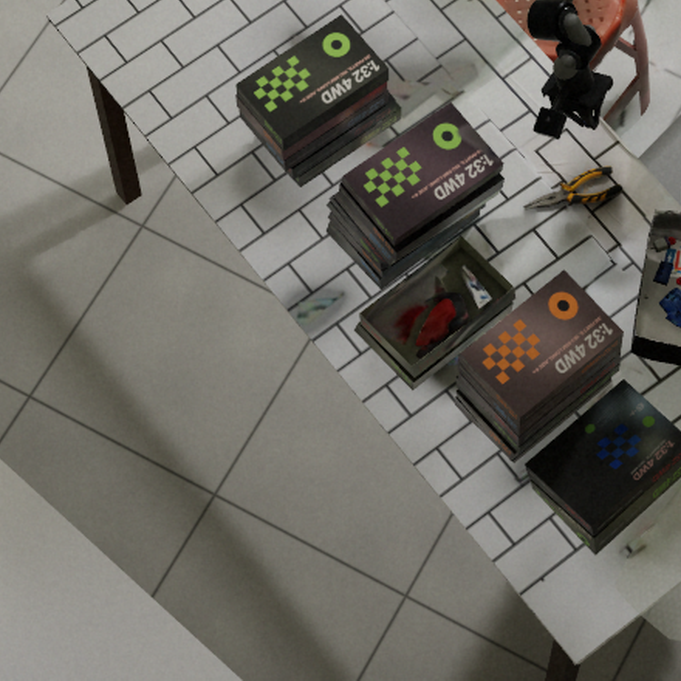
Q1. Can you estimate how far the open box at (658, 336) is from the dark toy box at (335, 59) (feet)?
A1. ~2 ft.

Q2. What depth would a depth sensor at the camera report for the dark toy box at (335, 59) (feet)?
A2. ~13 ft.

Q3. Distance of the open box at (658, 336) from the lens (feet)?
A3. ~13 ft.

